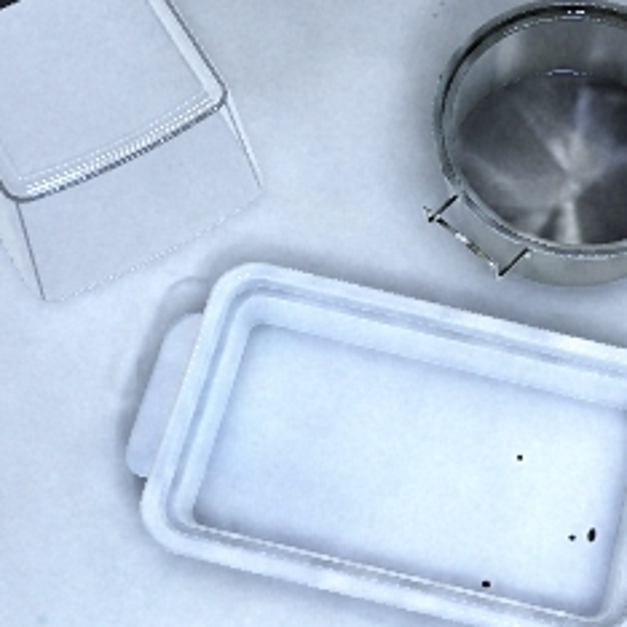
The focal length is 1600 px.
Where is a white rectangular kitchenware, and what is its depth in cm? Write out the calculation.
Pixel: (577, 510)
Edges: (385, 602), (456, 308)
Span in the image = √((456 - 385)² + (602 - 308)²) = 302 px
True span ≈ 10.0 cm
Distance from the camera = focal length · true span / span in the image = 1600 · 10.0 / 302 = 53.0 cm
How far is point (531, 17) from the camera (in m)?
0.555
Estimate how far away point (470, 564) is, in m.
0.511
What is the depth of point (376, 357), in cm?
53.7
